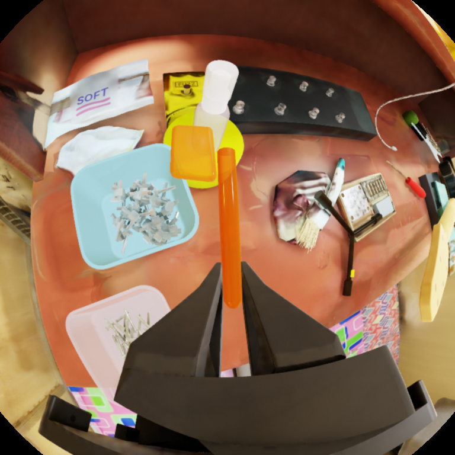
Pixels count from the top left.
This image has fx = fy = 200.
What lateral correction lines the TCP up with the white paint brush located at [317, 224]? I need it in centimetres.
right: 11.4 cm

What lateral correction lines the TCP up with the white soft packet located at [132, 79]? I need it in centimetres.
left: 13.6 cm

Which way, up or down in its own camera frame, should the end effector shift to point directly at the white soft packet located at [132, 79]?
up

